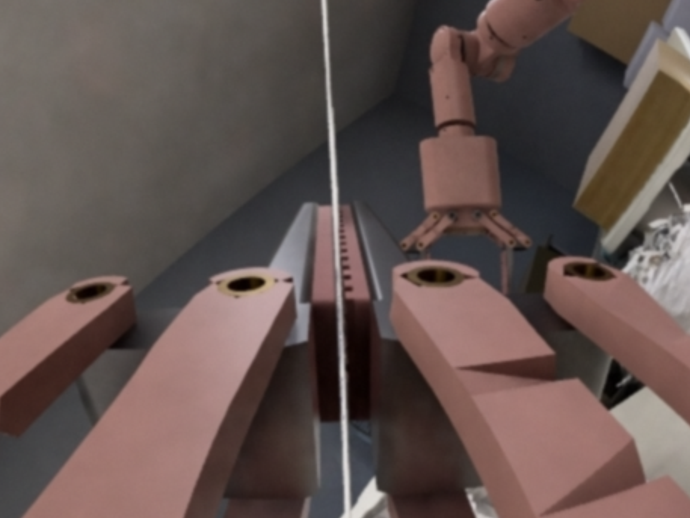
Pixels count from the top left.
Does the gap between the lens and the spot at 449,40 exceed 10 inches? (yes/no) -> yes
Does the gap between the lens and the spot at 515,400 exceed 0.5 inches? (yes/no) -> yes
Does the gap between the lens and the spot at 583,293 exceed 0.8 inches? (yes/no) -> yes
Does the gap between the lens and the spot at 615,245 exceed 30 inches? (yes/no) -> yes
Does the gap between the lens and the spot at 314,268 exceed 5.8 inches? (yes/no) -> no
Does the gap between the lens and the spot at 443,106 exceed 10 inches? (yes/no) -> yes
